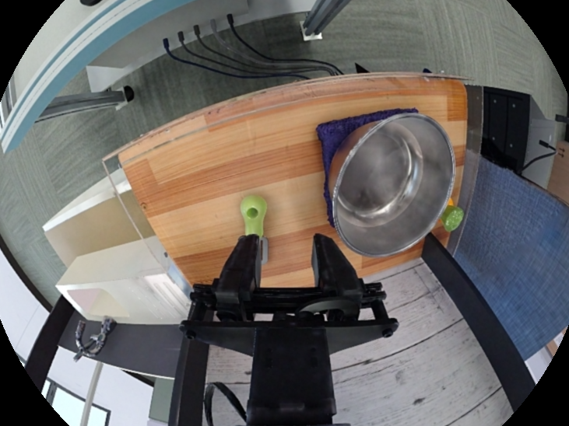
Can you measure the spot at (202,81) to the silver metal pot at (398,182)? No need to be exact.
~0.65 m

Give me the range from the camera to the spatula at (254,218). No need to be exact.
~0.19 m

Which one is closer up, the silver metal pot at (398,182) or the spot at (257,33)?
The silver metal pot at (398,182)

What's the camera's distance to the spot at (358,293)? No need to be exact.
~0.09 m

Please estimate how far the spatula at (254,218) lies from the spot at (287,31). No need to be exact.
~0.65 m

